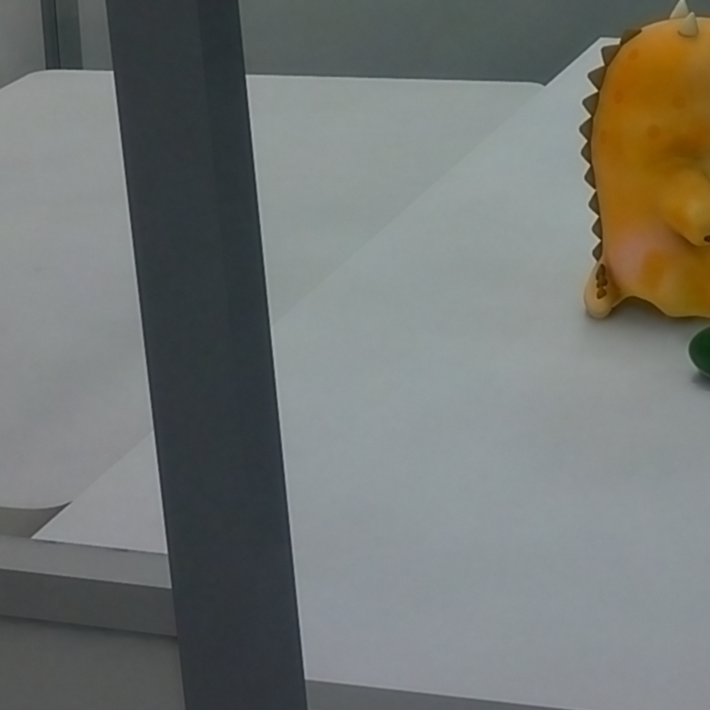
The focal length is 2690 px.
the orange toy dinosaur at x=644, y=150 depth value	2.0 metres
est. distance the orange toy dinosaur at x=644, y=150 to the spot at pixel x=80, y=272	0.5 metres
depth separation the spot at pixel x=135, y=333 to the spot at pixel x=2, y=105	0.8 metres
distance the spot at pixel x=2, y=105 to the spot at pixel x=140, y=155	2.1 metres
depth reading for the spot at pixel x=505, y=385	1.9 metres
